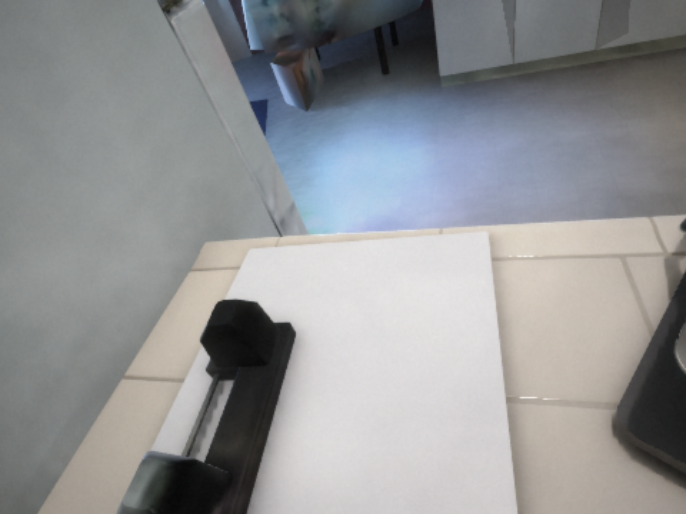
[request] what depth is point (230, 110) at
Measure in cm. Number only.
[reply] 49
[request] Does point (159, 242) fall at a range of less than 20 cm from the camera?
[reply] No
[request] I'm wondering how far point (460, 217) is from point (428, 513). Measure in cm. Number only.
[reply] 162
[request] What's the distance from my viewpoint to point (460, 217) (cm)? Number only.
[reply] 170
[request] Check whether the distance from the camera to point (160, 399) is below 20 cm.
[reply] No
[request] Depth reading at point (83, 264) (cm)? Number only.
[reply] 29
